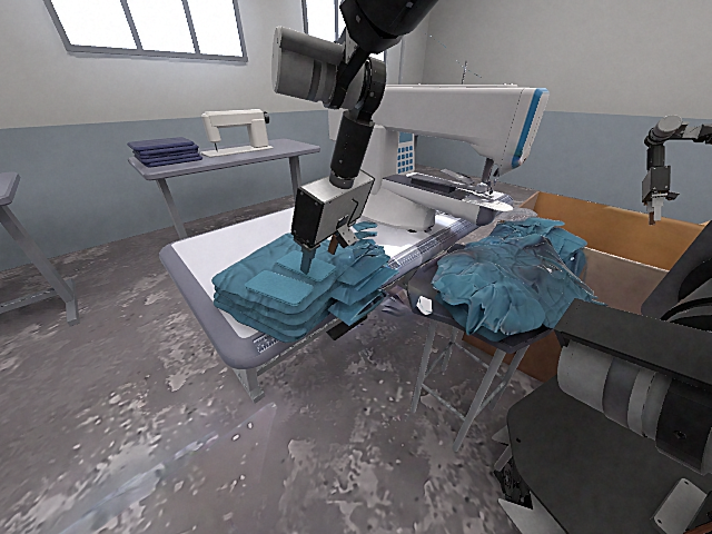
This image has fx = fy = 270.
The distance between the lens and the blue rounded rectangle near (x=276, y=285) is 48.6 centimetres.
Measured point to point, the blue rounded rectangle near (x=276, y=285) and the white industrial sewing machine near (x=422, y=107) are 57.6 centimetres apart.
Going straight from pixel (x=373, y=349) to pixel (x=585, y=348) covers 119.0 centimetres.
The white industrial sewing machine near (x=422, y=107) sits 68.1 centimetres from the camera.
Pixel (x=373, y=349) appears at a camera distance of 138.3 centimetres.
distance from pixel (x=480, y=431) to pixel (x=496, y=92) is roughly 114.9 centimetres
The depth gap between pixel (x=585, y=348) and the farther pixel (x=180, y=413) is 85.8 centimetres.
